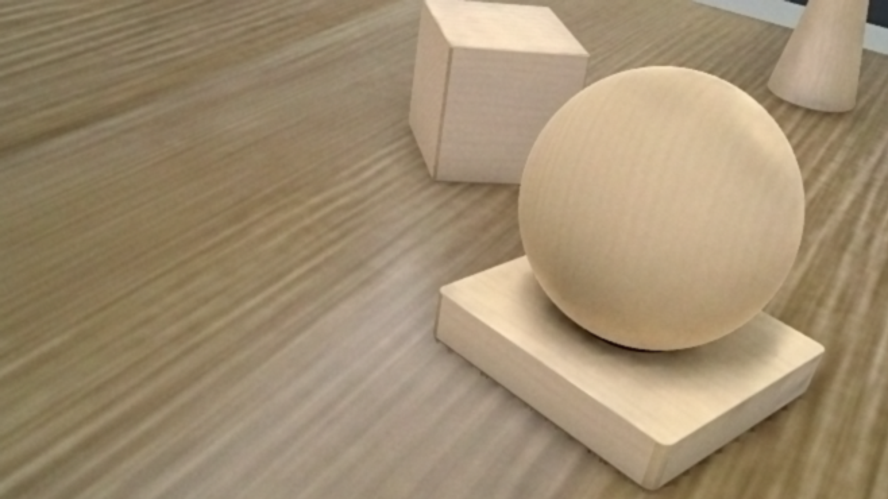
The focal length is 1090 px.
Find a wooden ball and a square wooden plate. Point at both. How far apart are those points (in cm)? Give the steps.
Wooden ball: pixel (632, 227), depth ≈ 14.2 cm
Square wooden plate: pixel (516, 331), depth ≈ 16.3 cm
Offset in the image plane ≈ 2.1 cm
Depth offset = 16.3 - 14.2 = 2.1 cm
Straight-line distance = √(offset in the image plane² + depth offset²) = √(2.1² + 2.1²) = 3.0 cm
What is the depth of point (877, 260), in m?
0.22
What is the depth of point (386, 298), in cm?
18.2
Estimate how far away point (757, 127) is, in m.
0.15
